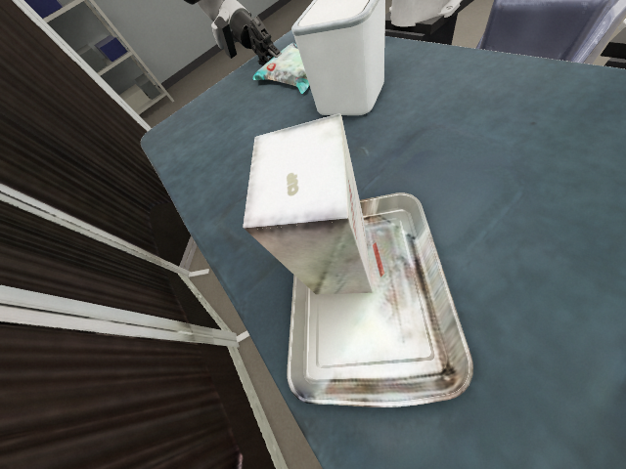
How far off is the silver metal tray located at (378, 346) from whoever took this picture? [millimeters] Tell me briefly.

Roughly 267 mm.

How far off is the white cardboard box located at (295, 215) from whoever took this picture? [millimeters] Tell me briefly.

Roughly 157 mm.

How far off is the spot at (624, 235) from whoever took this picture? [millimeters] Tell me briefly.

Roughly 255 mm.

